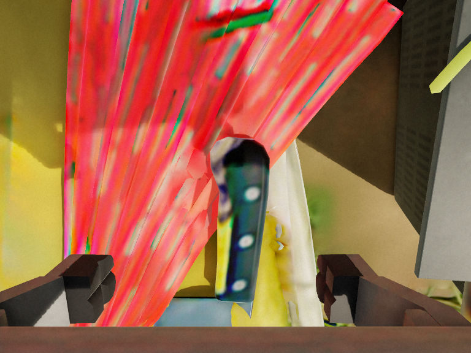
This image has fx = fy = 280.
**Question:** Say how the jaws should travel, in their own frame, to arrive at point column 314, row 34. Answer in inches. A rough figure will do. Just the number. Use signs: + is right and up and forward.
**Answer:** 2, 4, 3

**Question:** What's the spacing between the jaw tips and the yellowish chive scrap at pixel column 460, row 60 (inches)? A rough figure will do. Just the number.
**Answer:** 8

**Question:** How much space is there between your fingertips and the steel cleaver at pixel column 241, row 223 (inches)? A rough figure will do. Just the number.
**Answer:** 2

